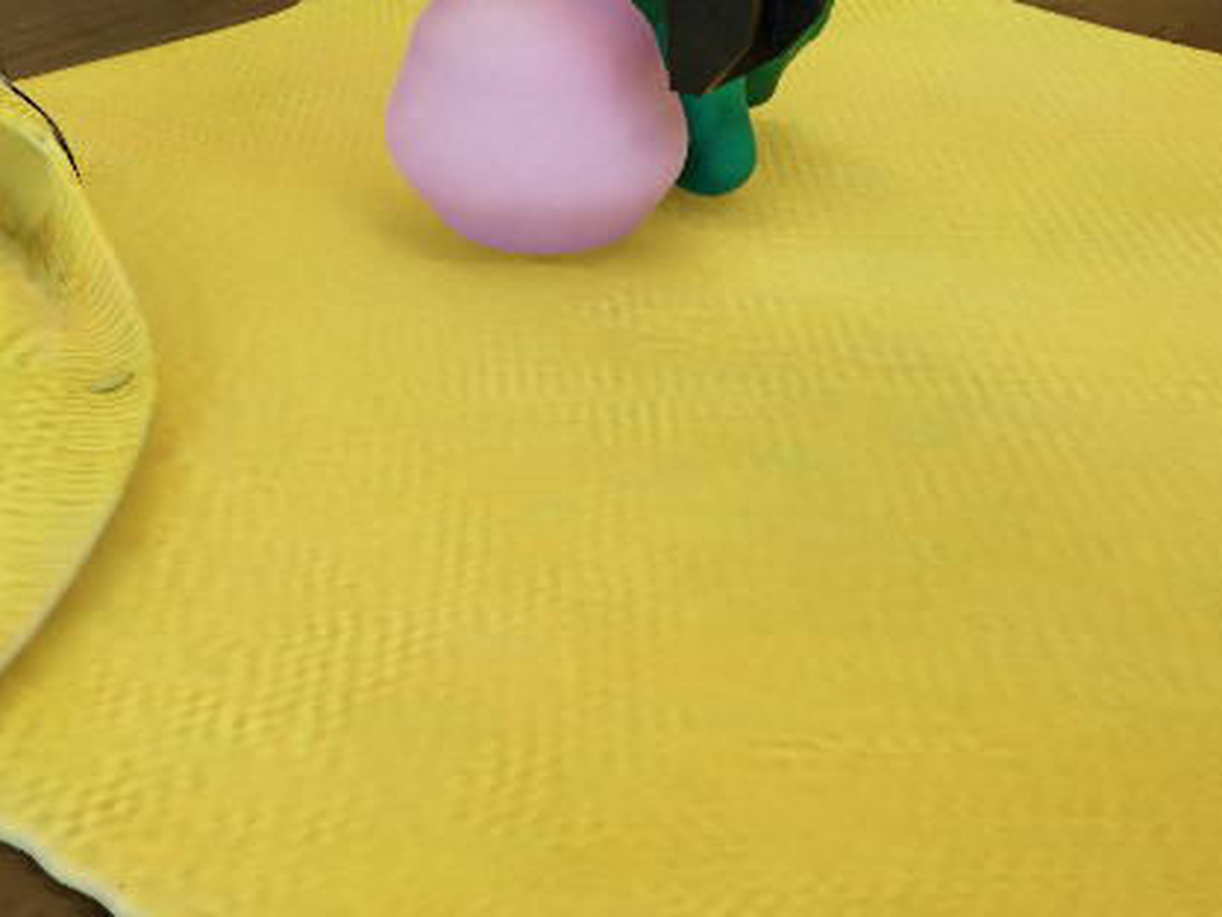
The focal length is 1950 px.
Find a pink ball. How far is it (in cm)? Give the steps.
Position in the image: (541, 101)
Edge pixels: (388, 108), (681, 108)
Size in pixels = 681 - 388 = 293 px
True size ≈ 4.0 cm
Distance from the camera = focal length · true size / size in pixels = 1950 · 4.0 / 293 = 26.6 cm
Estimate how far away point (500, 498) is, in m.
0.210
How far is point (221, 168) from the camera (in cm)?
29.8
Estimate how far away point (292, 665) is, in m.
0.180
